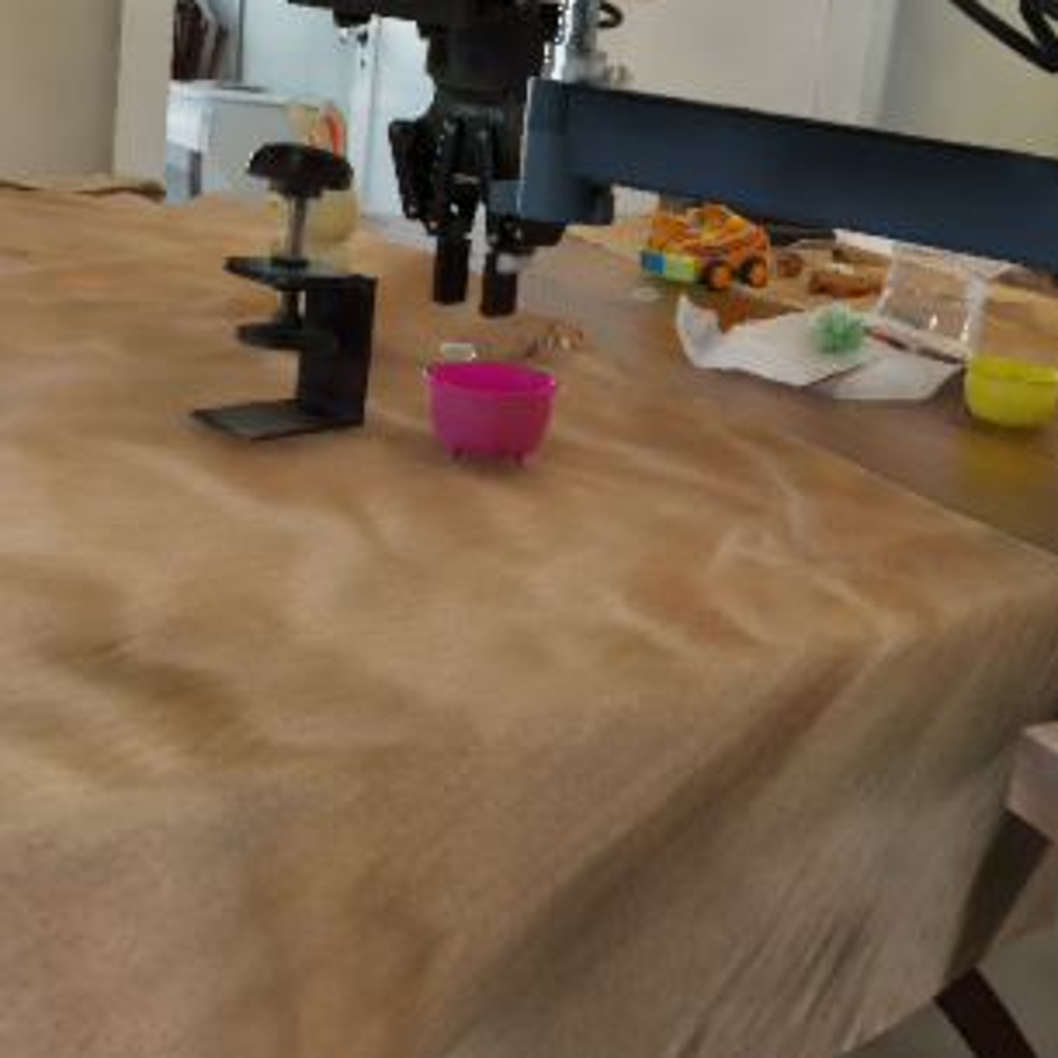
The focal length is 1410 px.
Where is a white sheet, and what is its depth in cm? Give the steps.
Position in the image: (761, 355)
Edges: (673, 320), (939, 383)
Apparent size = sqrt((939 - 673)^2 + (383 - 320)^2) = 273 px
Real size: about 18.0 cm
Depth = focal length * real size / apparent size = 1410 * 18.0 / 273 = 93.0 cm
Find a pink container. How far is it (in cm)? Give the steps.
Position in the image: (494, 414)
Edges: (427, 408), (551, 415)
Apparent size = sqrt((551 - 427)^2 + (415 - 408)^2) = 124 px
Real size: about 5.4 cm
Depth = focal length * real size / apparent size = 1410 * 5.4 / 124 = 61.4 cm
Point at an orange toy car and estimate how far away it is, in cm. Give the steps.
Position in the image: (723, 241)
Edges: (638, 248), (769, 248)
Apparent size = 769 - 638 = 131 px
Real size: about 11.7 cm
Depth = focal length * real size / apparent size = 1410 * 11.7 / 131 = 125.9 cm
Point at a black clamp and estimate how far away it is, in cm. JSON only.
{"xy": [338, 331], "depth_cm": 65.2}
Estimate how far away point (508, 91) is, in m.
0.760
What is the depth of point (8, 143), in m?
2.403
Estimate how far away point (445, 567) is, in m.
0.502
